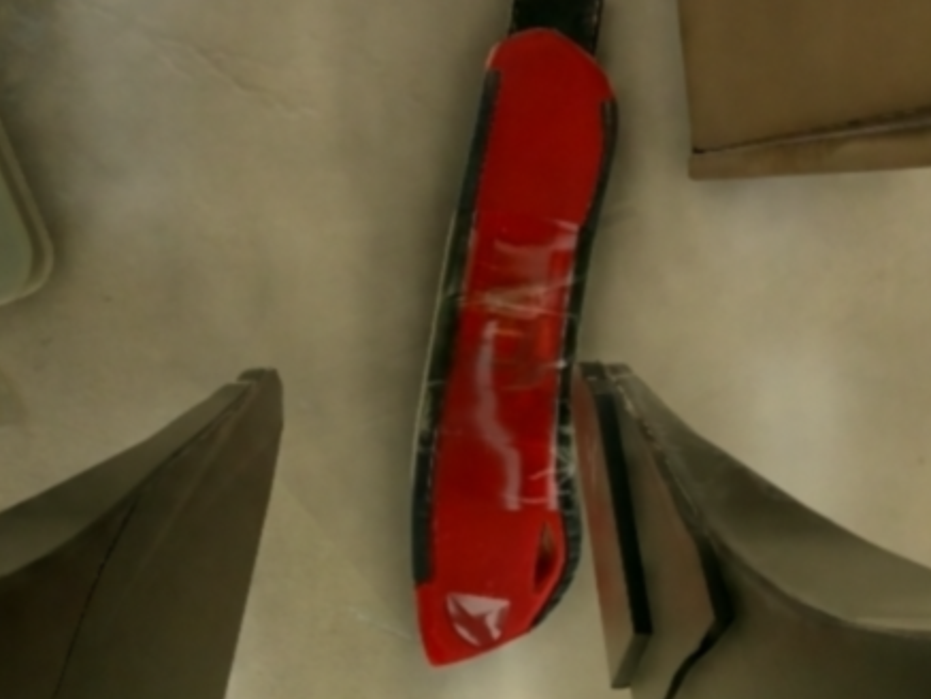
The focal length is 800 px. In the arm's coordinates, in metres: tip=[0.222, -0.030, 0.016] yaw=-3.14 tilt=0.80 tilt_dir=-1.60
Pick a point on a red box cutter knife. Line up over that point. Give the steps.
Red box cutter knife: at (482, 412)
Spot straight below the gripper: (434, 310)
Offset right in the image ~ 0.010 m
Offset up in the image ~ -0.020 m
Image right, in the arm's axes = (cos(yaw), sin(yaw)) = (cos(-3.14), sin(-3.14)) = (-1.000, -0.002)
Image up, in the arm's axes = (-sin(yaw), cos(yaw)) = (0.002, -1.000)
Move = offset right * image right + offset up * image up = 0.010 * (-1.000, -0.002) + (-0.020) * (0.002, -1.000) = (-0.010, 0.020) m
Goal = tip + move = (0.222, -0.030) + (-0.010, 0.020) = (0.212, -0.010) m
Distance to move = sqrt((-0.010)**2 + 0.020**2) = 0.022 m
Lined up before moving (within 0.02 m)? 0.022 >= 0.02, so no
